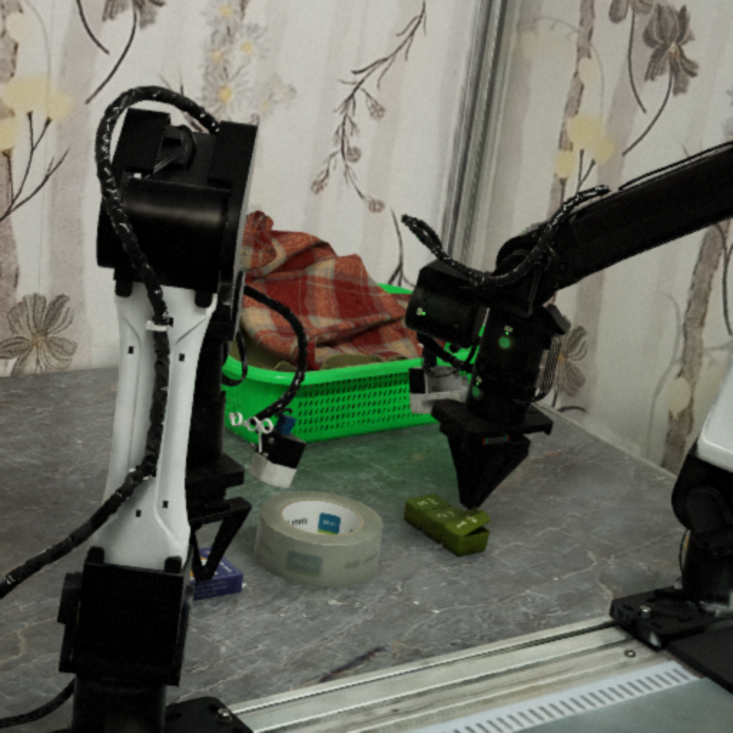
Prompt: checking depth order, the green box at x=464, y=527 or pixel x=159, y=659 nearer the camera? Tell me briefly.
Response: Going with pixel x=159, y=659.

Prompt: I want to know how far pixel x=504, y=63 is from the camera. Tell me briefly.
Response: About 214 cm.

Prompt: Checking: how far is the green box at x=464, y=527 from the clear tape roll at x=291, y=533? Tell me briefly.
Response: Somewhere around 19 cm.

Prompt: Distance from pixel x=488, y=603 to pixel x=119, y=470? Tell me briefly.
Response: That's roughly 51 cm.

Prompt: What's the z-distance of the clear tape roll at x=291, y=533 from the camera? Tell me briefly.
Response: About 148 cm.

Prompt: Could you estimate how far pixel x=119, y=470 is from the camera? Tell me briefly.
Response: Close to 110 cm.

Prompt: I'd like to know the distance between pixel x=78, y=341 and pixel x=387, y=531. Tell me briefly.
Response: Best guess: 55 cm.

Prompt: closer one? pixel x=78, y=341 / pixel x=488, y=603
Tell me briefly.
Response: Pixel x=488, y=603 is closest.

